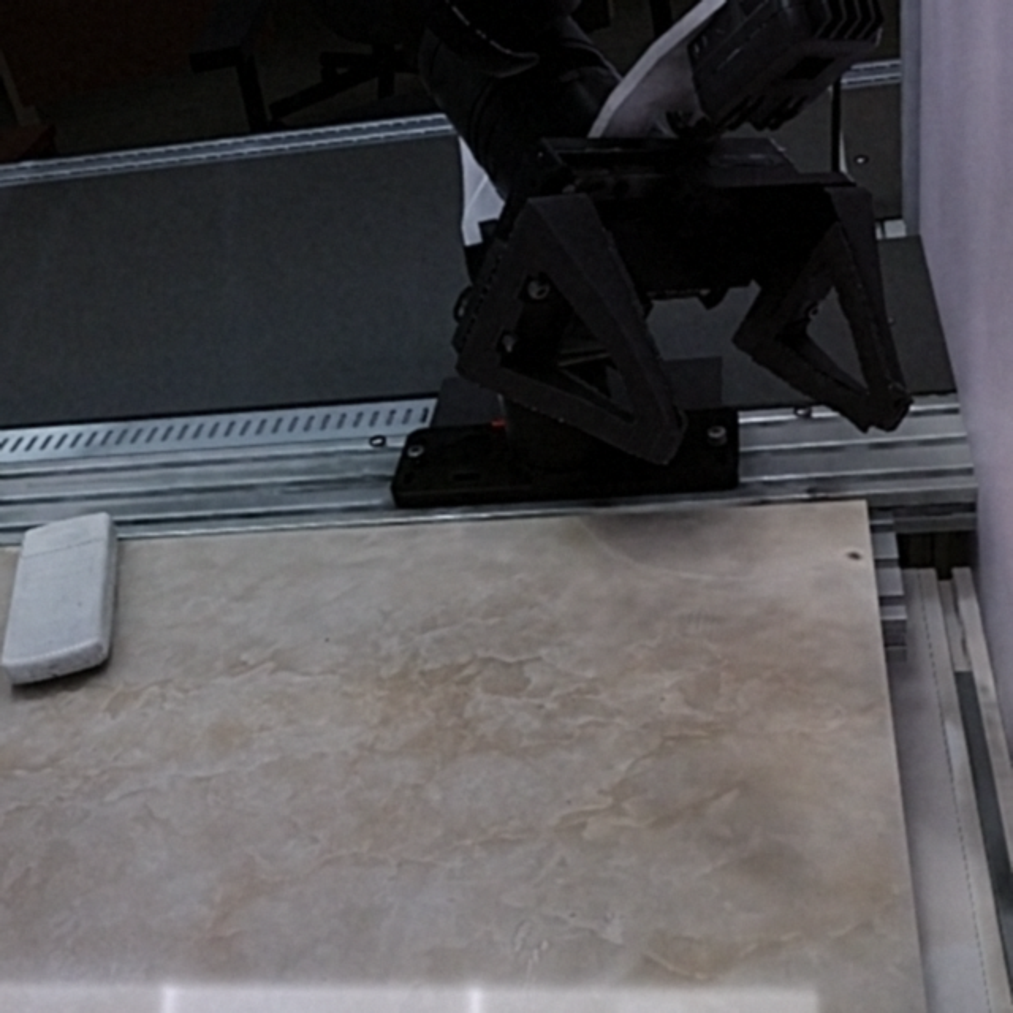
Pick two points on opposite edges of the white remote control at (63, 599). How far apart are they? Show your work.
Real size ≈ 5.7 cm
Opposite edges: (12, 594), (112, 604)
Size in pixels = √((112 - 12)² + (604 - 594)²) = 100 px
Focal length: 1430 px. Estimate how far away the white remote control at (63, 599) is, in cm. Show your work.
Distance = focal length · real size / size in pixels = 1430 · 5.7 / 100 = 81.5 cm
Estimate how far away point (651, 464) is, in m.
0.81
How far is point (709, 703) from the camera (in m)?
0.66
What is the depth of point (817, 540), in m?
0.74
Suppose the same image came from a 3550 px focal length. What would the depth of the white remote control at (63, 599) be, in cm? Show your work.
Distance = focal length · real size / size in pixels = 3550 · 5.7 / 100 = 202.3 cm
